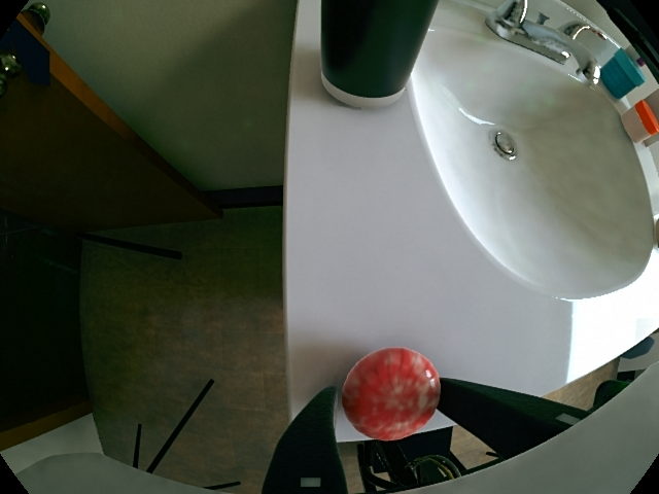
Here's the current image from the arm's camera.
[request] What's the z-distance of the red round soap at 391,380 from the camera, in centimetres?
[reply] It's about 11.1 centimetres away.
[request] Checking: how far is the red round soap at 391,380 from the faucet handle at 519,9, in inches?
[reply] ~15.1 inches
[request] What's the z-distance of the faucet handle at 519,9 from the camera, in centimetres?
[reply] The camera is 16.1 centimetres from the faucet handle at 519,9.
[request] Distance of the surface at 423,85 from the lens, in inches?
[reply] 9.8 inches from the camera.
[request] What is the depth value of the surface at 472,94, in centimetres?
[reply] Around 29.1 centimetres.
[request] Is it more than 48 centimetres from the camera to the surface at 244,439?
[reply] yep
